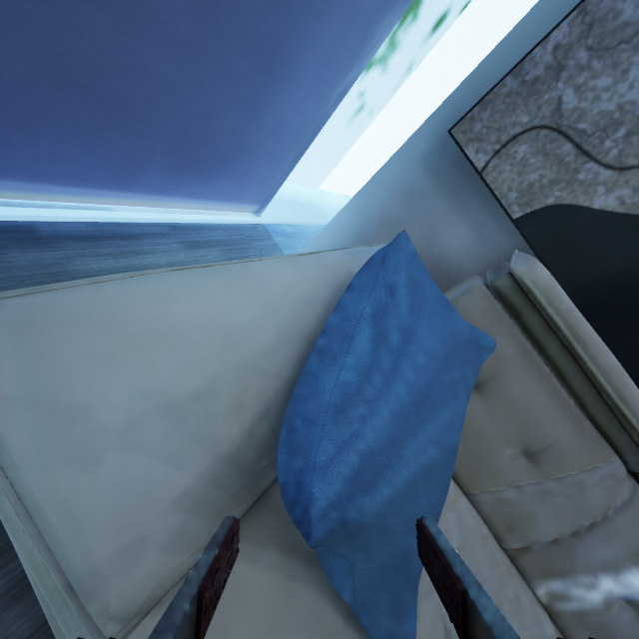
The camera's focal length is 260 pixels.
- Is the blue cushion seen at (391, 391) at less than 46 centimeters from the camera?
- yes
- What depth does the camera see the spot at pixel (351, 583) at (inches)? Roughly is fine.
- I'd estimate 10 inches.
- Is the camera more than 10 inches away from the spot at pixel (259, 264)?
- yes
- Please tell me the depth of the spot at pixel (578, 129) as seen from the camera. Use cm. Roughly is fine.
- 64 centimeters or so.
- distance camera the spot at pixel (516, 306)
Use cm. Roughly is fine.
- Close to 65 centimeters.
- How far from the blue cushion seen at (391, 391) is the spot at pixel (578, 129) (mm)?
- They're about 910 millimeters apart.
